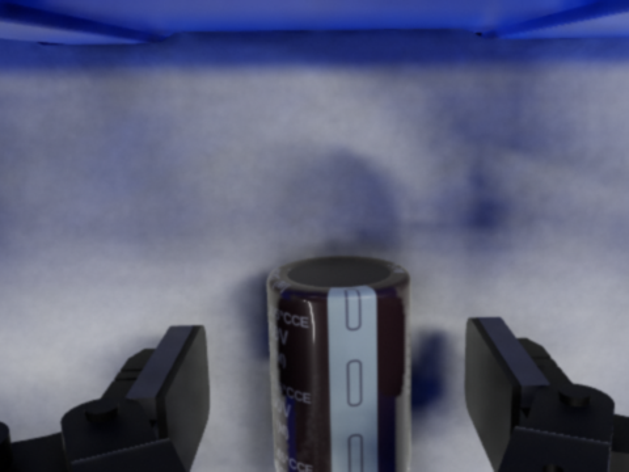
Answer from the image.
Is the spot at (575, 283) further back in the scene than the black capacitor located at (350, 331)? Answer yes or no. yes
Estimate the camera's range to the spot at (532, 4). 9.4 cm
Give me the depth of the spot at (381, 54). 15.1 cm
what depth is the spot at (178, 88) at 15.5 cm
